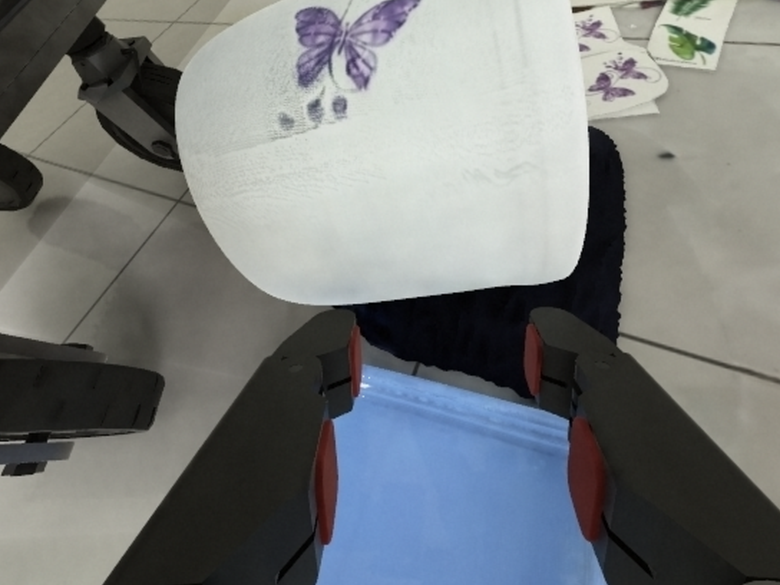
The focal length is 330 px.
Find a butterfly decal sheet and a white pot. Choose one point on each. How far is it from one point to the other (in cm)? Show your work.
Butterfly decal sheet: pixel (592, 23), depth ≈ 48.0 cm
White pot: pixel (382, 118), depth ≈ 15.4 cm
Difference in the image plane ≈ 37.2 cm
Depth difference = 48.0 - 15.4 = 32.6 cm
Distance = sqrt(difference in the image plane^2 + depth difference^2) = sqrt(37.2^2 + 32.6^2) = 49.5 cm
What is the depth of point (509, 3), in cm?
13.9
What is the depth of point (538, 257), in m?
0.186
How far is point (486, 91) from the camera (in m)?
0.144
